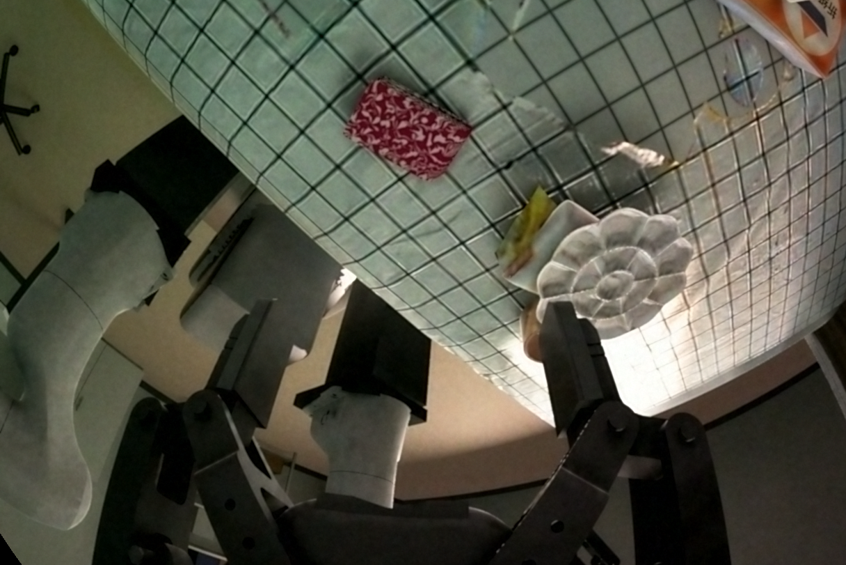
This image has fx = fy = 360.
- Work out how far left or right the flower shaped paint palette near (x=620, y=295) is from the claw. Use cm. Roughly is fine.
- 19 centimeters right
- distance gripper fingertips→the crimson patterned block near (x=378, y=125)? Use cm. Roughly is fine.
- approx. 21 centimeters
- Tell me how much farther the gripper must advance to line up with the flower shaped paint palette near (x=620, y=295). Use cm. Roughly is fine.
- approx. 17 centimeters
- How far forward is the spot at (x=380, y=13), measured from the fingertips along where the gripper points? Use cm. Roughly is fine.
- approx. 22 centimeters
